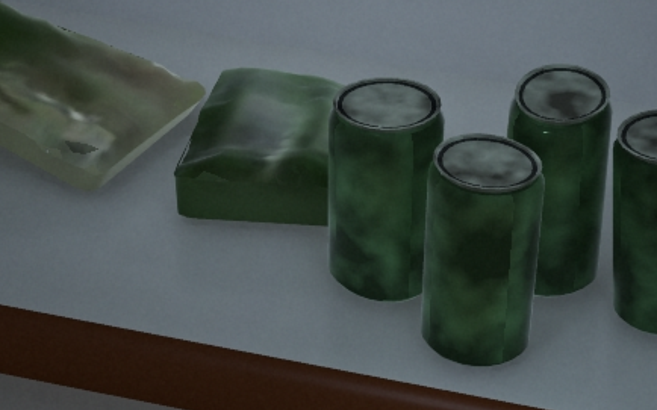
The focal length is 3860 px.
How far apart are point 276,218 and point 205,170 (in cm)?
5.0

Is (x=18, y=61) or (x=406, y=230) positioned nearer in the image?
(x=406, y=230)

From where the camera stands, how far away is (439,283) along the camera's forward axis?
2.05m

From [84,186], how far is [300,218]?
0.429 feet

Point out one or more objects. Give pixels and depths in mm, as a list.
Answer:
- pale green snack package [111,112]: 2242 mm
- green can [507,179]: 2028 mm

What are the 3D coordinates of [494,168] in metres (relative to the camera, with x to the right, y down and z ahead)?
(0.088, -0.019, 2.036)

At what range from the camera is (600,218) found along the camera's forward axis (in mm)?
2130

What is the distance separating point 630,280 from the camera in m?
2.09

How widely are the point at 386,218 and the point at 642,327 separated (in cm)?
15.2

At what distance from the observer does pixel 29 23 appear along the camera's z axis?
7.536 ft

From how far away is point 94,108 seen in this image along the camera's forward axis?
7.359 feet

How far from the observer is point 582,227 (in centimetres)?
211.6

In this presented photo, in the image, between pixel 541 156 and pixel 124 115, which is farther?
pixel 124 115

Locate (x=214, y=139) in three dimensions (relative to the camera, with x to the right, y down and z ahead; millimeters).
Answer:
(-66, -37, 2214)

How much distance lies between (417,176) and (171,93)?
0.24 m

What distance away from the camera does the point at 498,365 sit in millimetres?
2073

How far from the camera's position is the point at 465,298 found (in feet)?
6.71
